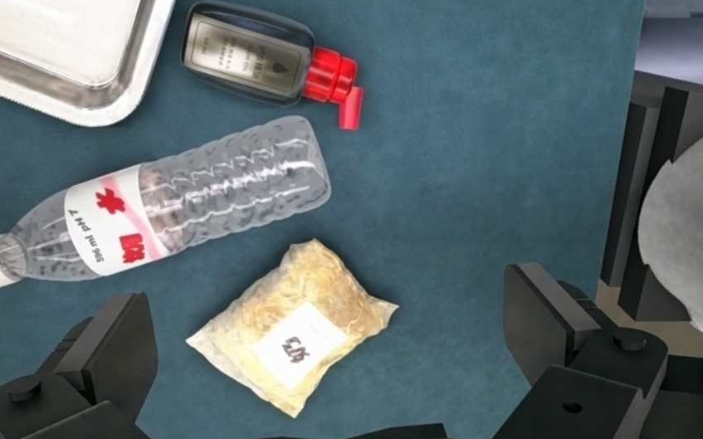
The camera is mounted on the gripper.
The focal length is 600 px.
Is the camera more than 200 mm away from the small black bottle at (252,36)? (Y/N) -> Y.
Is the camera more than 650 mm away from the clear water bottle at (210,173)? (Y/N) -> N.
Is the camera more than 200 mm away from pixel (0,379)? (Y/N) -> Y.
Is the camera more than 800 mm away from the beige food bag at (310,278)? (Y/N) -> N.
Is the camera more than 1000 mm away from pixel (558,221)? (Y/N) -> N.
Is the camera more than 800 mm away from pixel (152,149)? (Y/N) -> N.
